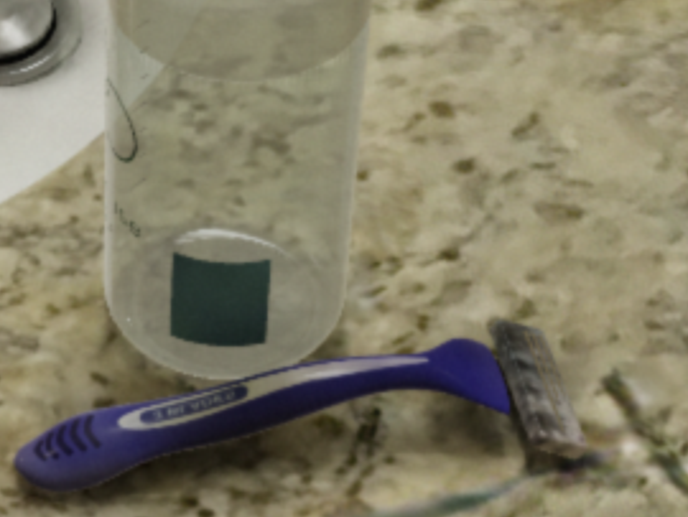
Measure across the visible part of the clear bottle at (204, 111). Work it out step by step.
Physical size ≈ 5.7 cm
Endpoints: (104, 110), (361, 114)
Size in pixels = √((361 - 104)² + (114 - 110)²) = 257 px
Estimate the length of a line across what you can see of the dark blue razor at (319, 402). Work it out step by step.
Physical size ≈ 11.3 cm
Endpoints: (15, 457), (499, 371)
Size in pixels = √((499 - 15)² + (457 - 371)²) = 492 px
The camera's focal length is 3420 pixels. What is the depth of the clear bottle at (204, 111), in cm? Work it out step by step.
Depth = focal length × physical size / size in pixels = 3420 × 5.7 / 257 = 75.9 cm
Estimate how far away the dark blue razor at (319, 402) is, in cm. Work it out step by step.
Depth = focal length × physical size / size in pixels = 3420 × 11.3 / 492 = 78.5 cm
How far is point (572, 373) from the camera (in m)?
0.81
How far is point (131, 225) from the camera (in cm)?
77.7
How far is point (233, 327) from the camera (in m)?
0.79
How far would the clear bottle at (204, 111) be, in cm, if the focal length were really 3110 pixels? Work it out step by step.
Depth = focal length × physical size / size in pixels = 3110 × 5.7 / 257 = 69.0 cm
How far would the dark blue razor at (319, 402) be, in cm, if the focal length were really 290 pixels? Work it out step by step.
Depth = focal length × physical size / size in pixels = 290 × 11.3 / 492 = 6.7 cm
